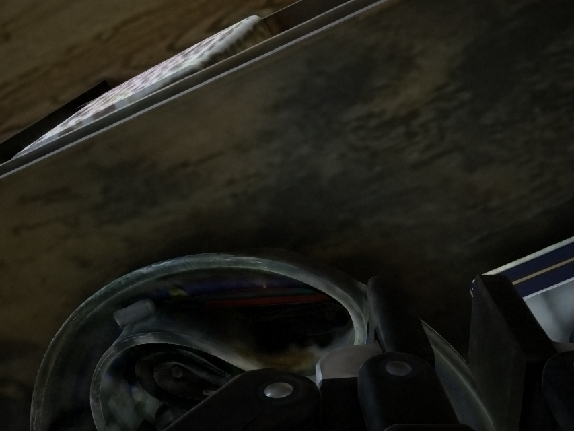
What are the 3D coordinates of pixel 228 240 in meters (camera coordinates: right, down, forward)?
(-0.031, 0.013, 0.437)

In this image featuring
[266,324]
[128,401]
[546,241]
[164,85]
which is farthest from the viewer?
[164,85]

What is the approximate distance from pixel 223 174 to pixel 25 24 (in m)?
0.927

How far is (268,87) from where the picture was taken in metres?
0.398

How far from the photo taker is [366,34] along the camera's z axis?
1.239 ft

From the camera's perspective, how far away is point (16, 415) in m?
0.521

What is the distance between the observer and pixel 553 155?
382mm

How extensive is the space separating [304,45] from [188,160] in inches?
3.42

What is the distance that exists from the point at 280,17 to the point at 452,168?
676mm

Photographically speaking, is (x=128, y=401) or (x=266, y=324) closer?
(x=266, y=324)

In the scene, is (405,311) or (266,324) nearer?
(405,311)

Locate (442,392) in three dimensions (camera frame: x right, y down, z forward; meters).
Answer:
(0.022, 0.025, 0.117)

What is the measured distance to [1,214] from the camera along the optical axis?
1.514 feet

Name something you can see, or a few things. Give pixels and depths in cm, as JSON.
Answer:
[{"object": "small grey block", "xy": [145, 304], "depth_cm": 42.7}]

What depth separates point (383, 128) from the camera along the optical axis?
394 mm

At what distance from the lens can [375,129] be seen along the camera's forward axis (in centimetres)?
39.5

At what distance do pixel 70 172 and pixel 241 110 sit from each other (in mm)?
104

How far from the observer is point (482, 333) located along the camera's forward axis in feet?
0.529
